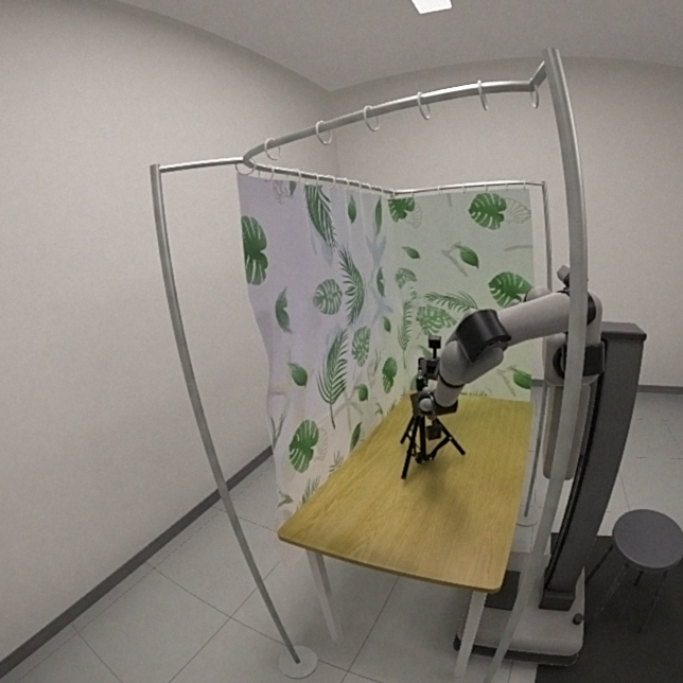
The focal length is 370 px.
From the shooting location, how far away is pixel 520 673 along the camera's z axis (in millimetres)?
820

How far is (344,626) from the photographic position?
1201 millimetres

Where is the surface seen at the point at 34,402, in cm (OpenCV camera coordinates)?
(-133.0, 23.7, 117.2)

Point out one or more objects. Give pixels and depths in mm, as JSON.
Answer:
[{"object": "stool", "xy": [640, 530], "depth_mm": 876}, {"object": "black tripod stand", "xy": [418, 458], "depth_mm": 1094}]

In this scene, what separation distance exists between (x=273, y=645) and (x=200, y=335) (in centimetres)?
169.9

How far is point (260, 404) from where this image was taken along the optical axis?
2574mm

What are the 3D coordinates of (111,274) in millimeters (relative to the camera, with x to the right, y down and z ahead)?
(-1126, -346, 1535)

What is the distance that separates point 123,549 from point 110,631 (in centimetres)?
47.6

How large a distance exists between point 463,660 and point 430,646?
27.2 cm

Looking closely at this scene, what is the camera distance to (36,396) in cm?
118.4

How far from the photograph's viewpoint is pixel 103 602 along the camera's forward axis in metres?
1.256

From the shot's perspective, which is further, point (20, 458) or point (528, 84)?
point (20, 458)

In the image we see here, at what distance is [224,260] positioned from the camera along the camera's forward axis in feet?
7.324

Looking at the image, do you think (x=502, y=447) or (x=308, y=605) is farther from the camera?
(x=308, y=605)

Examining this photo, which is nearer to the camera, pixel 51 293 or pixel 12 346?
pixel 12 346

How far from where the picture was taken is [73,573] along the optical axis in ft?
3.915

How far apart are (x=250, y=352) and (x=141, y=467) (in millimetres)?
1095

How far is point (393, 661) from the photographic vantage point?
1.004 meters
